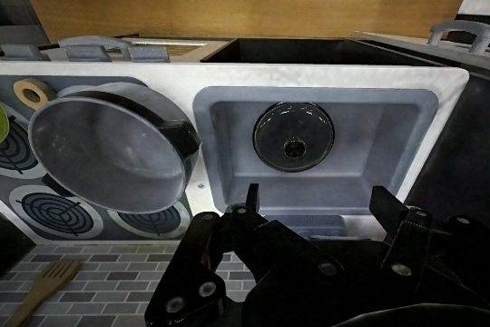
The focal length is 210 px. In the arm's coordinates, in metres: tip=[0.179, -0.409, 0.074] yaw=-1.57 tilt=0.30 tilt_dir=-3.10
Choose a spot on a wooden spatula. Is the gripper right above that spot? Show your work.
Wooden spatula: at (46, 287)
Where the gripper would land: (296, 122)
Offset right in the picture ≈ -0.346 m
Offset up in the picture ≈ -0.195 m
Picture right, in the arm's axes = (cos(yaw), sin(yaw)) = (cos(-1.57), sin(-1.57)) = (0.001, -1.000)
Picture up, in the arm's axes = (-sin(yaw), cos(yaw)) = (1.000, 0.001)
Move = offset right * picture right + offset up * picture up = -0.346 * (0.001, -1.000) + (-0.195) * (1.000, 0.001) = (-0.195, 0.346) m
Target = tip + move = (0.179, -0.409) + (-0.195, 0.346) = (-0.016, -0.063) m
Length of the move = sqrt((-0.195)^2 + 0.346^2) = 0.397 m
Lined up (within 0.02 m)? 0.397 >= 0.02, so no
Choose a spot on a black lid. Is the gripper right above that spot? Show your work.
Black lid: at (279, 143)
Where the gripper would land: (296, 122)
Offset right in the picture ≈ -0.022 m
Offset up in the picture ≈ -0.032 m
Picture right, in the arm's axes = (cos(yaw), sin(yaw)) = (cos(-1.57), sin(-1.57)) = (0.001, -1.000)
Picture up, in the arm's axes = (-sin(yaw), cos(yaw)) = (1.000, 0.001)
Move = offset right * picture right + offset up * picture up = -0.022 * (0.001, -1.000) + (-0.032) * (1.000, 0.001) = (-0.032, 0.022) m
Target = tip + move = (0.179, -0.409) + (-0.032, 0.022) = (0.147, -0.387) m
Length of the move = sqrt((-0.032)^2 + 0.022^2) = 0.039 m
Lined up (within 0.02 m)? 0.039 >= 0.02, so no
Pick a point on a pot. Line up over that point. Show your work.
Pot: at (80, 138)
Where the gripper would land: (296, 122)
Offset right in the picture ≈ -0.230 m
Offset up in the picture ≈ 0.012 m, after correcting for the viewing angle (in raw pixels, the point is below the landing spot)
Picture right, in the arm's axes = (cos(yaw), sin(yaw)) = (cos(-1.57), sin(-1.57)) = (0.001, -1.000)
Picture up, in the arm's axes = (-sin(yaw), cos(yaw)) = (1.000, 0.001)
Move = offset right * picture right + offset up * picture up = -0.230 * (0.001, -1.000) + 0.012 * (1.000, 0.001) = (0.012, 0.230) m
Target = tip + move = (0.179, -0.409) + (0.012, 0.230) = (0.191, -0.179) m
Length of the move = sqrt(0.012^2 + 0.230^2) = 0.230 m
Lined up before moving (within 0.02 m)? 0.230 >= 0.02, so no
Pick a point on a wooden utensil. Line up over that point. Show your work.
Wooden utensil: at (30, 101)
Where the gripper would land: (296, 122)
Offset right in the picture ≈ -0.265 m
Offset up in the picture ≈ 0.047 m
Picture right, in the arm's axes = (cos(yaw), sin(yaw)) = (cos(-1.57), sin(-1.57)) = (0.001, -1.000)
Picture up, in the arm's axes = (-sin(yaw), cos(yaw)) = (1.000, 0.001)
Move = offset right * picture right + offset up * picture up = -0.265 * (0.001, -1.000) + 0.047 * (1.000, 0.001) = (0.047, 0.265) m
Target = tip + move = (0.179, -0.409) + (0.047, 0.265) = (0.226, -0.144) m
Length of the move = sqrt(0.047^2 + 0.265^2) = 0.269 m
Lined up before moving (within 0.02 m)? 0.269 >= 0.02, so no
